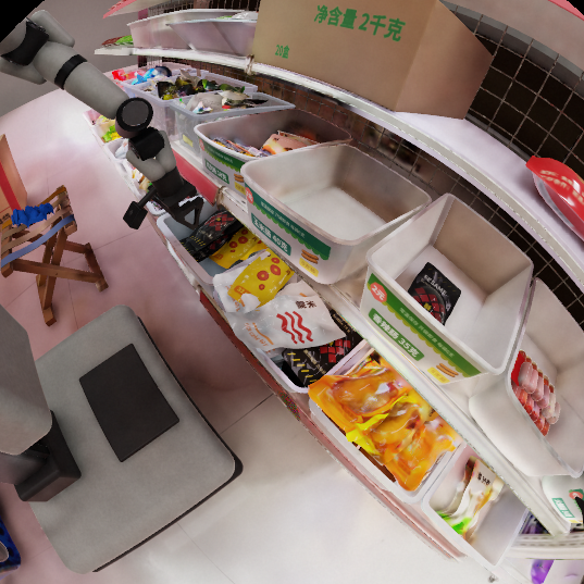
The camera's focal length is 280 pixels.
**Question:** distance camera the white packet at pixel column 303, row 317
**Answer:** around 48.8 centimeters

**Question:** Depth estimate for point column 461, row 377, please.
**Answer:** around 27.7 centimeters

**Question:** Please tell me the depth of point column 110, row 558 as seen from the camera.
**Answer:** around 27.2 centimeters

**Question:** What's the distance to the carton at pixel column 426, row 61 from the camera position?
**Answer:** around 19.6 centimeters

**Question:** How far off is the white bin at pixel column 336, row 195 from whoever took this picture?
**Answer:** around 53.6 centimeters

